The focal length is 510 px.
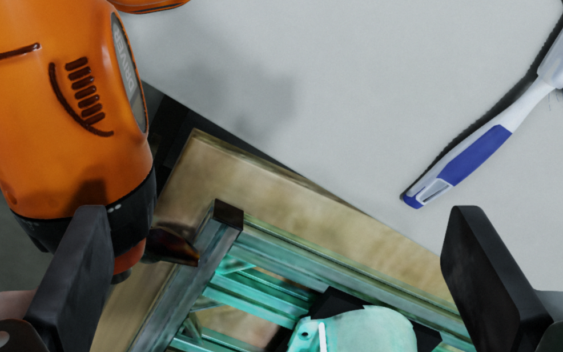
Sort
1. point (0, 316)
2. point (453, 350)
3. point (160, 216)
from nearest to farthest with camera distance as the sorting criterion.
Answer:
point (0, 316) < point (160, 216) < point (453, 350)

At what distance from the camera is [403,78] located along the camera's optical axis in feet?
1.33

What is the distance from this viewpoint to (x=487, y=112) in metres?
0.42

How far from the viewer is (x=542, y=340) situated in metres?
0.09

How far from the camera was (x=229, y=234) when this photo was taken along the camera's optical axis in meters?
0.60

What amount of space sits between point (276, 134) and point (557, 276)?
0.32 metres

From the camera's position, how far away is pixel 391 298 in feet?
2.16

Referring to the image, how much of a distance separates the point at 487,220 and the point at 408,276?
59.9 cm

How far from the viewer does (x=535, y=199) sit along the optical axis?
1.543ft

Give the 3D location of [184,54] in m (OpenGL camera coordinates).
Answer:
(-0.074, 0.092, -0.385)

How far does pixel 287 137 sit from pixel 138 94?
0.26 m

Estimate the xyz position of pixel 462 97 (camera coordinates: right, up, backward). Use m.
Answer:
(0.143, 0.062, -0.416)

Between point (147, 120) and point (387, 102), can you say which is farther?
point (387, 102)

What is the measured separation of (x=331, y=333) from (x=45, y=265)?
1257mm

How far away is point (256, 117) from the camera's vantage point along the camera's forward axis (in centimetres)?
41.5

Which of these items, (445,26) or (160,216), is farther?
(160,216)

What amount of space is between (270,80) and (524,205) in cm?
25.7

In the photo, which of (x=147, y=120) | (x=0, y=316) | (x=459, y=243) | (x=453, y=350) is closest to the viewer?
(x=0, y=316)

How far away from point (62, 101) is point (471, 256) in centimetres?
11.3

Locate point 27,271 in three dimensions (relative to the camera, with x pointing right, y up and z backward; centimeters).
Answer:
(-81.1, -30.3, -160.1)

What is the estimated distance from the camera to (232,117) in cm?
41.4

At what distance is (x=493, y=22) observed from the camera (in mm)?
386

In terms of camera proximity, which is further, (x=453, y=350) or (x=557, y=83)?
(x=453, y=350)
